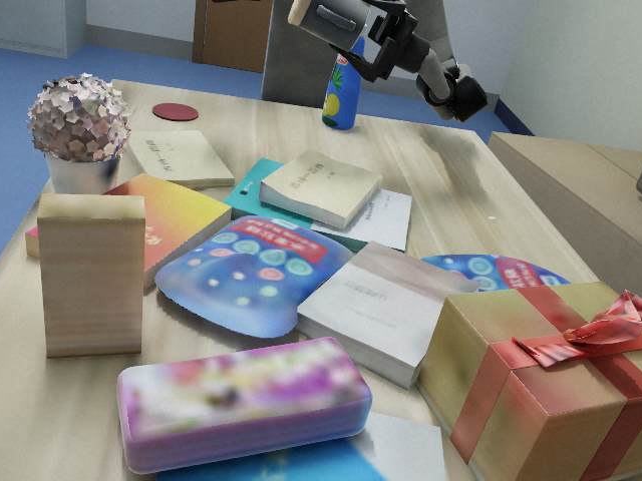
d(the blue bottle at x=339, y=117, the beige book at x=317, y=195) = 42.3 centimetres.
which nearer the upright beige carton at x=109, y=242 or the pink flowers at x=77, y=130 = The upright beige carton.
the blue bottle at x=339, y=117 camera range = 126.2 centimetres.
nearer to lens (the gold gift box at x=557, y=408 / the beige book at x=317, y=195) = The gold gift box.
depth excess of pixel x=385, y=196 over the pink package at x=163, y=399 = 49.7 centimetres.
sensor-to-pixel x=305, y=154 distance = 100.0 centimetres.
